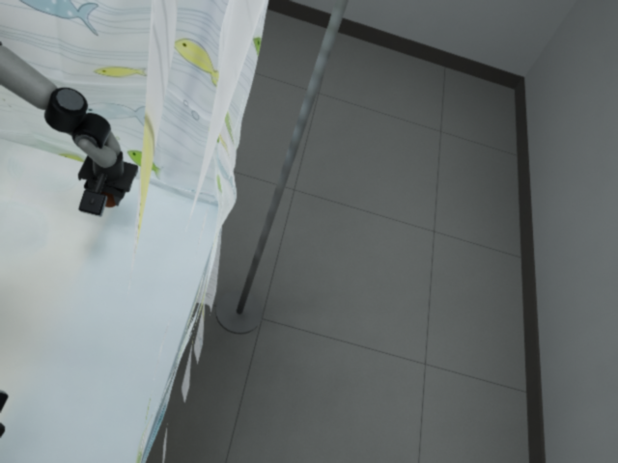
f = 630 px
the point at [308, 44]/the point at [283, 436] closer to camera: point at [283, 436]
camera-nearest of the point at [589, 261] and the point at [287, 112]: point at [589, 261]
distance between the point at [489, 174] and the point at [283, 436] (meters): 1.6
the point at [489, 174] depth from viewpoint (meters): 2.8
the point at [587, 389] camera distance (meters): 1.9
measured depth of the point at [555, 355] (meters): 2.1
